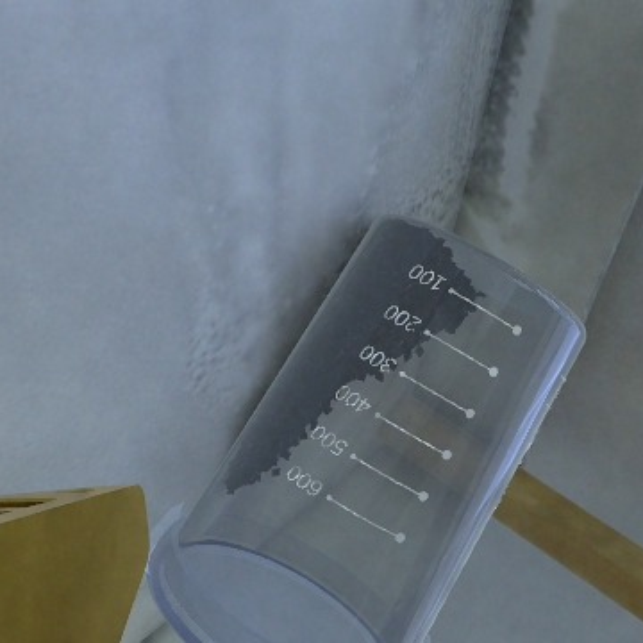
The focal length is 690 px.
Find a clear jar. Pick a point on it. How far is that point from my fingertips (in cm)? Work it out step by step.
Where the fingertips would meet: pixel (419, 527), depth: about 12.5 cm
Clear jar: pixel (349, 559), depth: about 19.8 cm
Ahead = object depth - fingertip depth = 19.8 - 12.5 = 7.3 cm
Right of the fingertips: about -1.9 cm
Down from the fingertips: about 3.1 cm
Distance = sqrt(ahead^2 + right^2 + down^2) = sqrt(7.3^2 + (-1.9)^2 + 3.1^2) = 8.2 cm
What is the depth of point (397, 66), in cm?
21.5
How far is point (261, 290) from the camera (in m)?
0.215
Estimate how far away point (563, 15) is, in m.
0.243
